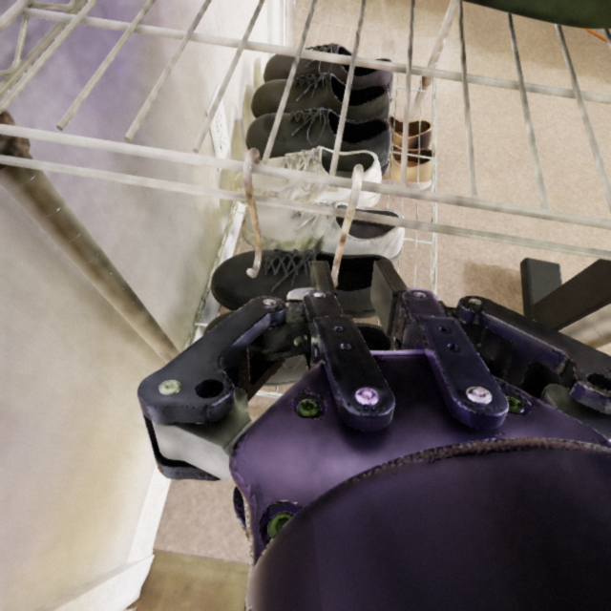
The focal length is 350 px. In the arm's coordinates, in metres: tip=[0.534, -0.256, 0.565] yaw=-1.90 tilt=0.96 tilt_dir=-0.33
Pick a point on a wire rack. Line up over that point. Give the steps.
Wire rack: pixel (16, 159)
Going straight down, the gripper lands at: (300, 427)
Offset right in the image ~ -0.159 m
Offset up in the image ~ 0.051 m
Image right, in the arm's axes = (cos(yaw), sin(yaw)) = (cos(-1.90), sin(-1.90)) = (-0.323, -0.946)
Image up, in the arm's axes = (-sin(yaw), cos(yaw)) = (0.946, -0.323)
Move = offset right * image right + offset up * image up = -0.159 * (-0.323, -0.946) + 0.051 * (0.946, -0.323) = (0.100, 0.134) m
Target = tip + move = (0.534, -0.256) + (0.100, 0.134) = (0.634, -0.122) m
Length of the move = sqrt(0.100**2 + 0.134**2) = 0.167 m
Already lined up (within 0.02 m)? 0.167 >= 0.02, so no
